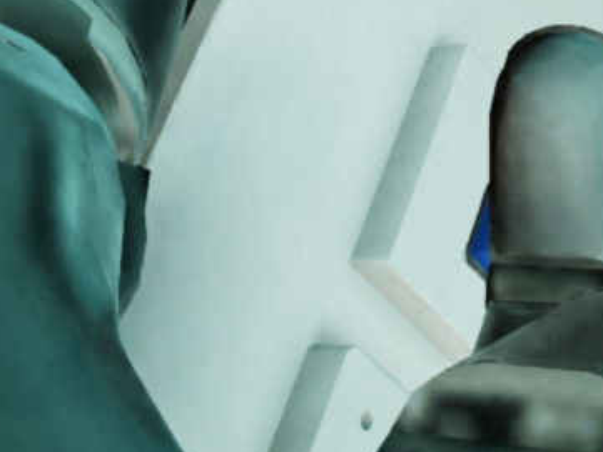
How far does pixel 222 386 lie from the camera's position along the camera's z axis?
0.241 meters

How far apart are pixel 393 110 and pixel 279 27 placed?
3.4cm

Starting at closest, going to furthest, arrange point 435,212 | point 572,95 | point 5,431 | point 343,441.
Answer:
1. point 5,431
2. point 572,95
3. point 343,441
4. point 435,212

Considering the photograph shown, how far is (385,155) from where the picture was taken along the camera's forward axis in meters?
0.275

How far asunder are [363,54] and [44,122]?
0.207 metres

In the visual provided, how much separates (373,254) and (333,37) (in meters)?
0.039

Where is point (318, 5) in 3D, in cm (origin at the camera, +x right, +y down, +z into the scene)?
(0.3, -3.8, 26.1)

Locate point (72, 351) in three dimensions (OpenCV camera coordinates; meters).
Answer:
(-0.009, 0.005, 0.055)

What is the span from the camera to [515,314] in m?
0.146

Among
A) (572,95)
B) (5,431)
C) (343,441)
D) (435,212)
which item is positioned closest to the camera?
(5,431)

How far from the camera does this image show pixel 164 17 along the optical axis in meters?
0.083

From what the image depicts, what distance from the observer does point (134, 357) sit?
226mm

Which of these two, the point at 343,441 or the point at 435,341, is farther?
the point at 435,341

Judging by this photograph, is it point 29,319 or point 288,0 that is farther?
point 288,0

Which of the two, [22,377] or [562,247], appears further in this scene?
[562,247]

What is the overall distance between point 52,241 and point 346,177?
207mm

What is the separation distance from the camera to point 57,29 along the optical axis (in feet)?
0.245

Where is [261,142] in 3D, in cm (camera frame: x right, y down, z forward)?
(-0.7, -1.4, 24.9)

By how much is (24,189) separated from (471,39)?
24.2 cm

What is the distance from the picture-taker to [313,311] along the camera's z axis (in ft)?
0.848

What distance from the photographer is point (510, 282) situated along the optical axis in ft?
0.497

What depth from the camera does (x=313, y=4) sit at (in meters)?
0.260
